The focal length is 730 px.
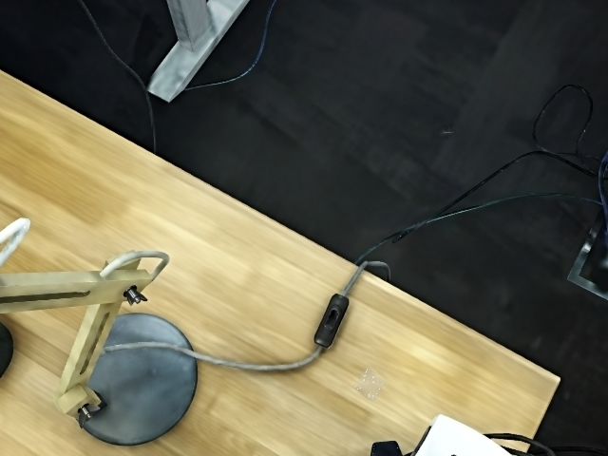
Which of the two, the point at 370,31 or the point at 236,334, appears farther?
the point at 370,31

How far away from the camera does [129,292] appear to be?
62.9 cm

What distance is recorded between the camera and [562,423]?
152.3 centimetres

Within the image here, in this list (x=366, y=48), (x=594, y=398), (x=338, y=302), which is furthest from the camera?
(x=366, y=48)

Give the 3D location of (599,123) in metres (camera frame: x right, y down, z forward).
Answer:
(0.718, -0.252, 1.761)

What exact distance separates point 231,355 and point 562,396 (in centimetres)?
96.6

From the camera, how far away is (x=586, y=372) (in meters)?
1.558

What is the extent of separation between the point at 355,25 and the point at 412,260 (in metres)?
0.648

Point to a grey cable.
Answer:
[384,265]

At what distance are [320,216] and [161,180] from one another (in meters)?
0.803

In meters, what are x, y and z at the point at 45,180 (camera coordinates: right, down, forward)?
(-0.331, -0.061, 0.927)

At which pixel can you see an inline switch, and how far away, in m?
(324,329), 0.835 m

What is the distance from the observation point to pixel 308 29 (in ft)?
6.139

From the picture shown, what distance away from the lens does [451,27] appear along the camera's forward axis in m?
1.865

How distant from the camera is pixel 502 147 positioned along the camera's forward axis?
5.724 feet

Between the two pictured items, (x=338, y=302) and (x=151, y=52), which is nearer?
(x=338, y=302)

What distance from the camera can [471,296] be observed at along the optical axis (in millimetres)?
1621

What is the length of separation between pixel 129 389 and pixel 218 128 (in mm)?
1044

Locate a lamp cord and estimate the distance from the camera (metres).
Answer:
(106,350), 0.764 metres

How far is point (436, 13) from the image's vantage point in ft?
6.167
